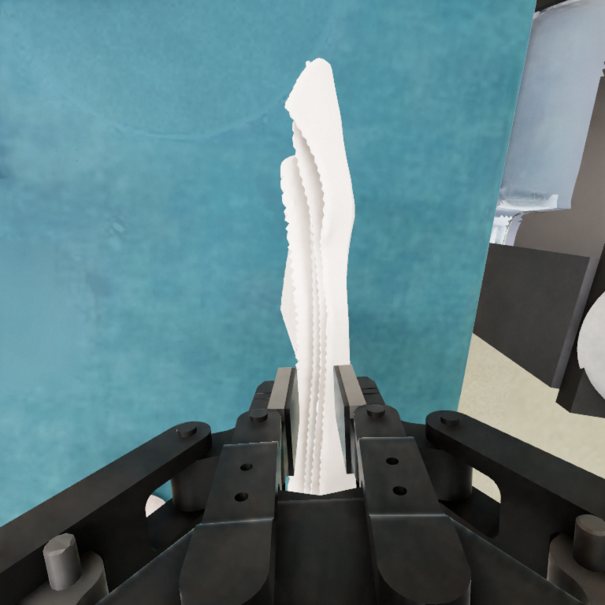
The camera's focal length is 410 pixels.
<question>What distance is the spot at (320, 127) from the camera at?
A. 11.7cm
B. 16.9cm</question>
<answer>B</answer>
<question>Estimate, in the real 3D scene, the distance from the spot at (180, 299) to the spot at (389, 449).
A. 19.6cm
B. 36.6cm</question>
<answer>B</answer>
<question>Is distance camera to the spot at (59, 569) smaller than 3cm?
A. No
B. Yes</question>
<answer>A</answer>
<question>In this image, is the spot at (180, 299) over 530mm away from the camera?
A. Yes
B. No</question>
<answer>B</answer>
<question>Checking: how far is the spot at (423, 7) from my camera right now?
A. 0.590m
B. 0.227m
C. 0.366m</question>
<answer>C</answer>
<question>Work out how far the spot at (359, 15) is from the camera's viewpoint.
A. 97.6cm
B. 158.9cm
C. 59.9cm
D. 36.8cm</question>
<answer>D</answer>
